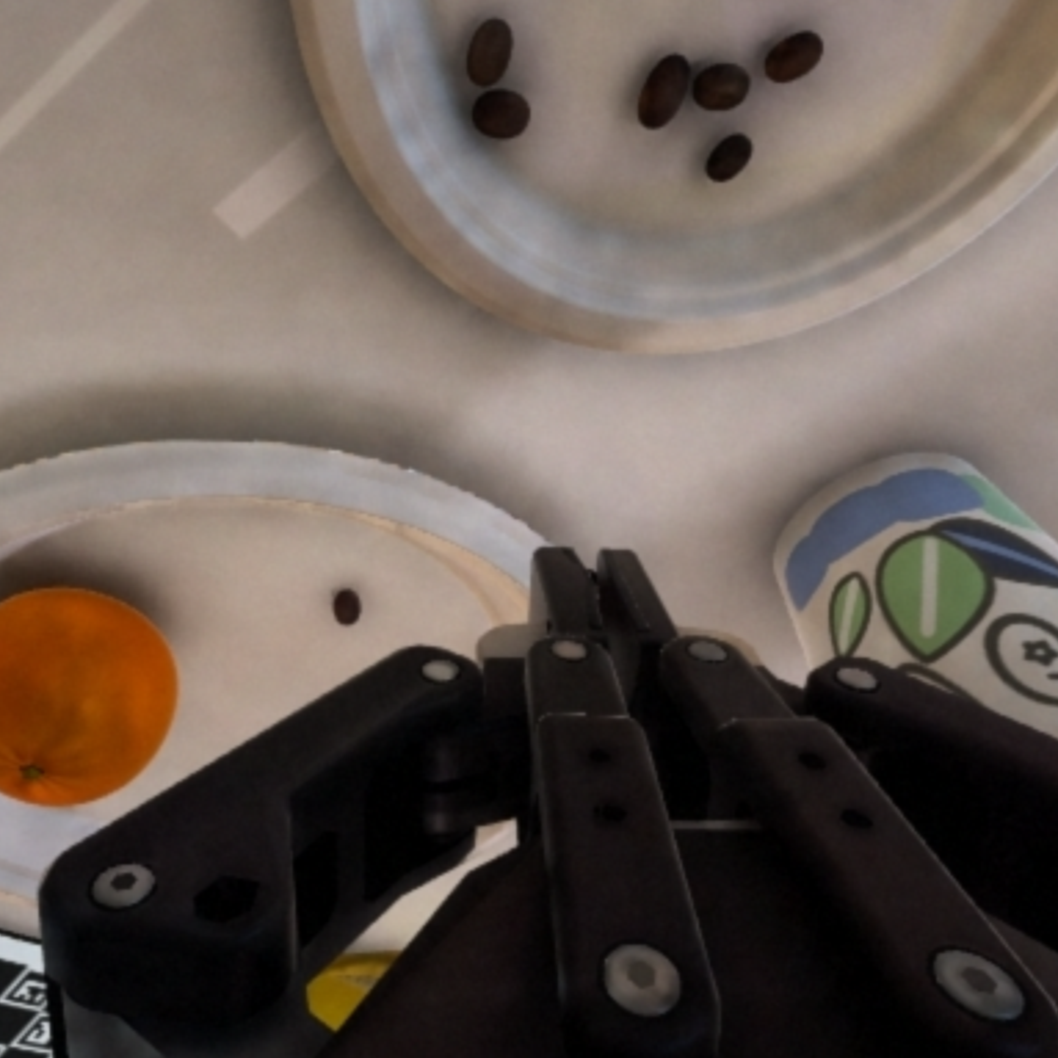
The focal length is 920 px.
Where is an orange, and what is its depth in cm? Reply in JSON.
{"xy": [59, 691], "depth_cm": 20.3}
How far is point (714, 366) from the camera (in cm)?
21.5
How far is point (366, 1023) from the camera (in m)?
0.073
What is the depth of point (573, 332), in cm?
18.4
